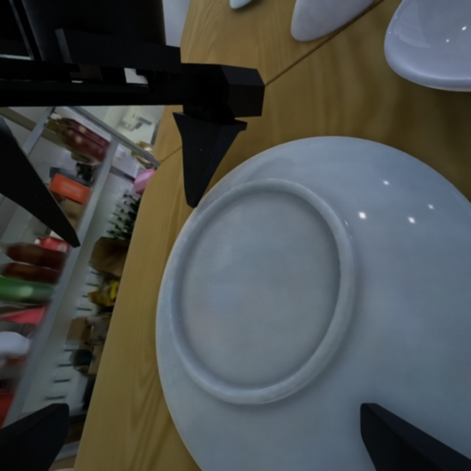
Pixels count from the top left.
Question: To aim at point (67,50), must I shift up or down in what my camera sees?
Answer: up

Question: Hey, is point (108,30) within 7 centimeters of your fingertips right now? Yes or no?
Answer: No.

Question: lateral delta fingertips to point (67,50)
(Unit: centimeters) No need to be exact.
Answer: left by 6

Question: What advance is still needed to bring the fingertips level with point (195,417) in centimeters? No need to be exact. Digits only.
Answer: 5

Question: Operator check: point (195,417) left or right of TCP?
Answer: left

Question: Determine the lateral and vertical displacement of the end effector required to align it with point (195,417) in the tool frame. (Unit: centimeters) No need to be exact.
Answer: left by 2 and down by 4

